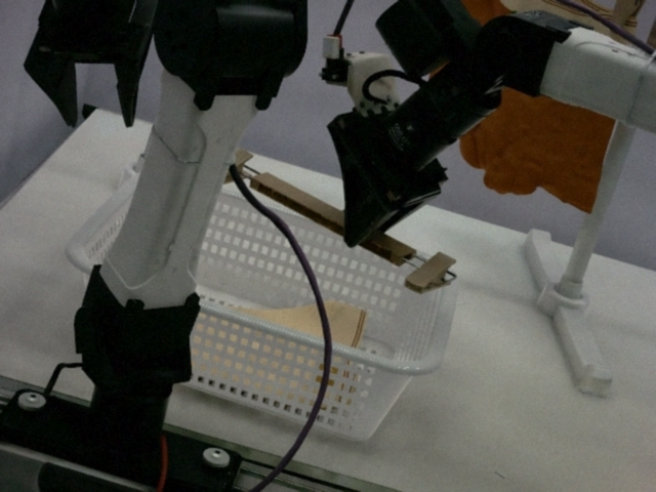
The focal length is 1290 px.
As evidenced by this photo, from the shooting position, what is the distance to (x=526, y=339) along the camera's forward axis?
1.476 m

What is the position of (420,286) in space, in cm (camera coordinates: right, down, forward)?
(8.3, 3.6, 114.7)

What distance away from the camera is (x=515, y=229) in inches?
71.39

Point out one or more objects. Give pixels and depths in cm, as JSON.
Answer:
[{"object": "empty wooden hanger", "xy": [323, 214], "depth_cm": 123.2}, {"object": "white plastic basket", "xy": [208, 287], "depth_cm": 137.6}]

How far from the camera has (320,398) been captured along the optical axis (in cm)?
101.2

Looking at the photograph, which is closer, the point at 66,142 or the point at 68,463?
the point at 68,463

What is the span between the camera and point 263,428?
116.9 centimetres

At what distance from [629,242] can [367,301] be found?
58.5cm

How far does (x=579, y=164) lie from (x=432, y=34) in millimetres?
316

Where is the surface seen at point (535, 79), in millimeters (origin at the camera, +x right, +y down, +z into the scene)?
(169, -135, 1046)

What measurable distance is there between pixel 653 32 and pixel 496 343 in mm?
386

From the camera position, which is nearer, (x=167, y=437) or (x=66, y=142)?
(x=167, y=437)

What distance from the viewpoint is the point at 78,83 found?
5.837 ft

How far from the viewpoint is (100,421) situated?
3.396 ft

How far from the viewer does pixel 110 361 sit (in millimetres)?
1008

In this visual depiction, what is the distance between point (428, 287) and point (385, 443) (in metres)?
0.156

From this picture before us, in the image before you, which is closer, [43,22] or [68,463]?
[68,463]

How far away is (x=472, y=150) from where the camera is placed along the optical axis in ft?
4.956
